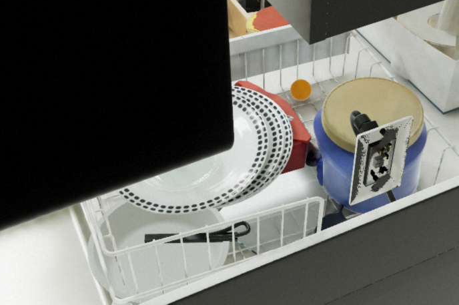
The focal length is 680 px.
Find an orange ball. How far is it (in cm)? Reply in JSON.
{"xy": [299, 92], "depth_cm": 124.5}
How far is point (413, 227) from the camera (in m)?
0.927
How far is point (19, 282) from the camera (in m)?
1.184
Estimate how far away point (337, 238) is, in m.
0.864
